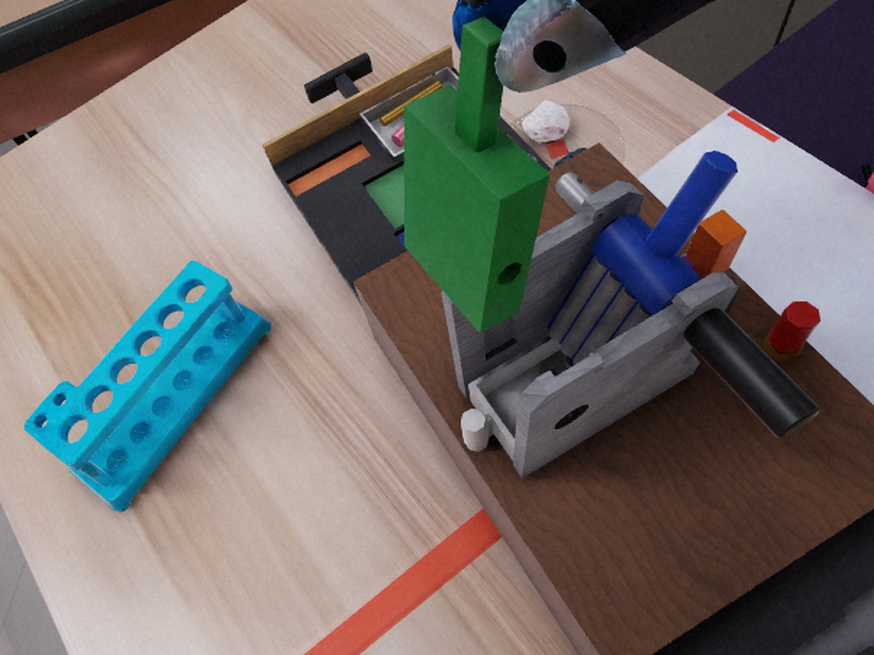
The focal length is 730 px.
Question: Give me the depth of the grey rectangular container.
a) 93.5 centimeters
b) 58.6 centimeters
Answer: b

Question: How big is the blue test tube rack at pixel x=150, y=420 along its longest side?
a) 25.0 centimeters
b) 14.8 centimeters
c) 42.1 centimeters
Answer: b

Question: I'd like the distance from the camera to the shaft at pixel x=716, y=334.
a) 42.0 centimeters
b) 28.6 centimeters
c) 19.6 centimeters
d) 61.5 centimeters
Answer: b

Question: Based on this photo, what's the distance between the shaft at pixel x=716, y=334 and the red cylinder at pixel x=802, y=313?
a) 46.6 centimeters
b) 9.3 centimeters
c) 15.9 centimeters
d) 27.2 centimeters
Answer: b

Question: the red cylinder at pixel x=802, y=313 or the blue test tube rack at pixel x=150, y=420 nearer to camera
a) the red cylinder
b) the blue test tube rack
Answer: a

